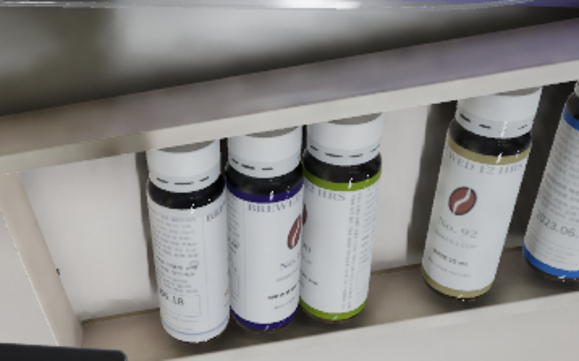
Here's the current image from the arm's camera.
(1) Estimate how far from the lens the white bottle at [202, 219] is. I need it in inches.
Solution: about 8.2in
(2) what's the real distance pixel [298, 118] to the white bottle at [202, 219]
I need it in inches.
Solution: about 1.6in
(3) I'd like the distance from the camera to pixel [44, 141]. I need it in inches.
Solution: about 7.4in
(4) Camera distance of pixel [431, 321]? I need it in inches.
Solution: about 9.9in
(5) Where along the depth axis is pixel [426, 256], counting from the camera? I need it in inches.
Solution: about 9.7in
